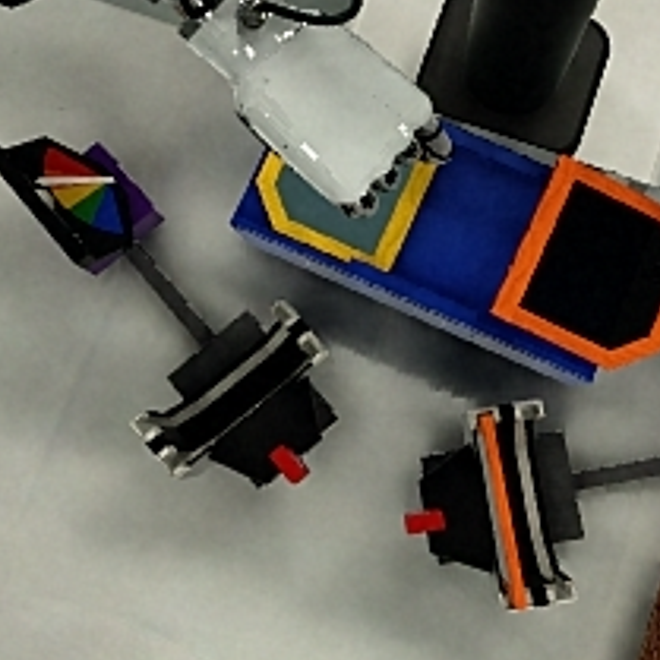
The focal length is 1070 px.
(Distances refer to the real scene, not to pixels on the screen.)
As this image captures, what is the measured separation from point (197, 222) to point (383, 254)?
0.187 meters

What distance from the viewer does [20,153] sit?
0.852 meters

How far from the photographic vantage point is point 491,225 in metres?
0.842

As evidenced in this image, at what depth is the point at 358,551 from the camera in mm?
898

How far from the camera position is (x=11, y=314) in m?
0.936

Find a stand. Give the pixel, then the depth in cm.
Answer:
[276,412], 76.4 cm

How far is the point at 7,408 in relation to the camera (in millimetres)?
928

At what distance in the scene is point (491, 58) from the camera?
1138mm

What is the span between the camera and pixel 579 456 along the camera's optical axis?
0.894 m

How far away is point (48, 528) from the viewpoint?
916 mm

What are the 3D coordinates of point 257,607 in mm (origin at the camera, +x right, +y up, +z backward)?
(-56, -221, -899)

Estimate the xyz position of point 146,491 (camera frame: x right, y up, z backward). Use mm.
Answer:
(-149, -130, -914)
